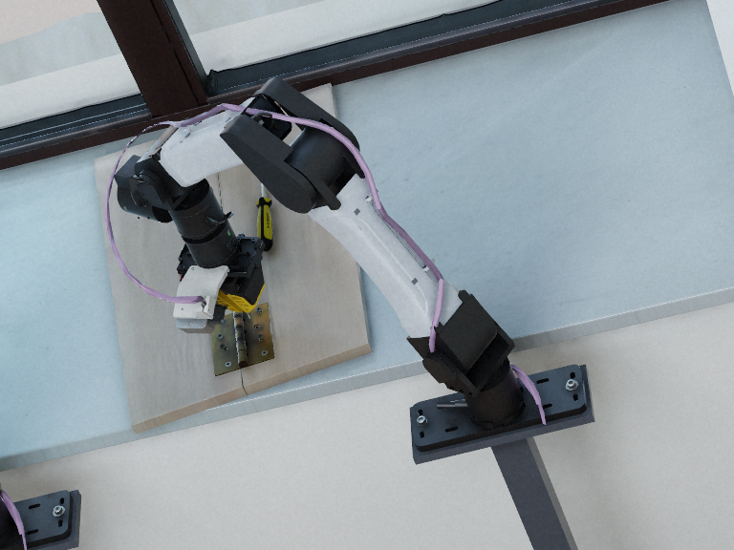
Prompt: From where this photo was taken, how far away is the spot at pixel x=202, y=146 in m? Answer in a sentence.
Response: Relative to the camera, the spot at pixel x=202, y=146 sits at a depth of 2.9 m.

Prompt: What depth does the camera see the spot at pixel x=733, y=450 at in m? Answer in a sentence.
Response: From the lens, the spot at pixel x=733, y=450 is about 3.2 m away.

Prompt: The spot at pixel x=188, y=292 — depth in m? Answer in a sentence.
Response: The spot at pixel x=188, y=292 has a depth from the camera of 3.1 m.

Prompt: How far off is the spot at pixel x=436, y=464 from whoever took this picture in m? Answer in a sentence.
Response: Measured from the camera, the spot at pixel x=436, y=464 is 3.2 m away.

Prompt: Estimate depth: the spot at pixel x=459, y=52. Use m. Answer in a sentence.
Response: In this image, the depth of the spot at pixel x=459, y=52 is roughly 3.5 m.

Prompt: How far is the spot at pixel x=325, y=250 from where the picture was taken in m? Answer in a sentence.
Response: The scene depth at the spot at pixel x=325, y=250 is 3.3 m.

